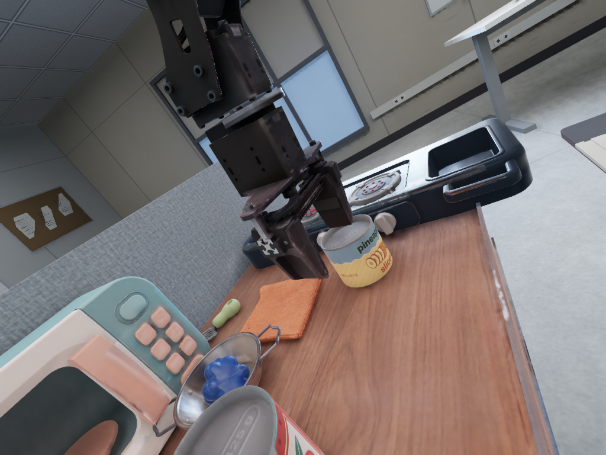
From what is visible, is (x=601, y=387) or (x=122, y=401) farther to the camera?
(x=601, y=387)

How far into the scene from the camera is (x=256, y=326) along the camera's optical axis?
1.118ft

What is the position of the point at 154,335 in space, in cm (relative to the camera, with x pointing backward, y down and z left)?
(-28.4, 11.1, 15.4)

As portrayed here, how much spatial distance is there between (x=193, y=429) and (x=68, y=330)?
6.51 inches

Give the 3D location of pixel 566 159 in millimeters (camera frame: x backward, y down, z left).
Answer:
(-1390, -345, -1328)

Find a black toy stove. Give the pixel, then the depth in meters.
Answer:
[450, 175], 0.309 meters

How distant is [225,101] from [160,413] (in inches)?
11.14

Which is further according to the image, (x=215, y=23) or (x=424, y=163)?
(x=424, y=163)

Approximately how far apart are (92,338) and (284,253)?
21.5 centimetres

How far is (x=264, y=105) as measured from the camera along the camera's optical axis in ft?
0.47

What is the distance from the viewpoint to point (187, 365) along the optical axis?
30.4cm

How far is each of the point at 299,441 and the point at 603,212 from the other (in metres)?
1.44

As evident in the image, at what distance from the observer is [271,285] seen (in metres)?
0.41

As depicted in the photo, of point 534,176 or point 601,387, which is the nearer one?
point 601,387

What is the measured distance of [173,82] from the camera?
144mm

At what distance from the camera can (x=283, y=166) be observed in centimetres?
16.1

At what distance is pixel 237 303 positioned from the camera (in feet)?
1.35

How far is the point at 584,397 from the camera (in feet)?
2.11
